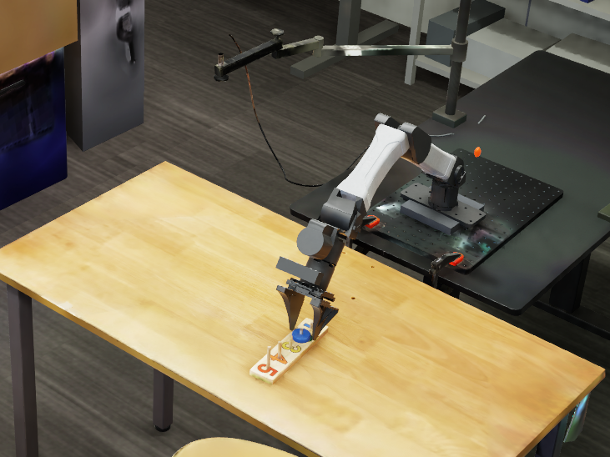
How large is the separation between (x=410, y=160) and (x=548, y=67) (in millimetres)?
1205

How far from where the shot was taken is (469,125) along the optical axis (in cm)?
368.4

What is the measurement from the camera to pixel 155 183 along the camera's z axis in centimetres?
333.7

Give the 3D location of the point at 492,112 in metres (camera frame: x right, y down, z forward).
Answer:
(0.498, -0.307, 3.752)

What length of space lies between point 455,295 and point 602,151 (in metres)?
0.586

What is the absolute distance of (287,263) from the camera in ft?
8.959

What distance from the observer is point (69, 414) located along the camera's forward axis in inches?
149.49

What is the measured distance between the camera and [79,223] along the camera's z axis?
3.165 m

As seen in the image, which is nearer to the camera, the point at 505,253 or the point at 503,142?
the point at 505,253

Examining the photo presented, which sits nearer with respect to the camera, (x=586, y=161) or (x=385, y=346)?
(x=385, y=346)

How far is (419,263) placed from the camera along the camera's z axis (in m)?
3.122

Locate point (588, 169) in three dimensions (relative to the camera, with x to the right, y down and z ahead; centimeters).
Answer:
(70.7, -14.7, 352.9)

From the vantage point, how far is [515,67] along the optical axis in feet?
13.104

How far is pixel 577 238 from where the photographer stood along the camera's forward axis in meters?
3.255

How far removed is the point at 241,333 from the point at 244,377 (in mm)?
143

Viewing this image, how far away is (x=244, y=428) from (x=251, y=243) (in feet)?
2.714

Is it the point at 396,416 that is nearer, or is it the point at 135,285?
the point at 396,416

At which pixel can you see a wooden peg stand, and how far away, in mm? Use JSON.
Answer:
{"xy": [273, 362], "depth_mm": 2771}
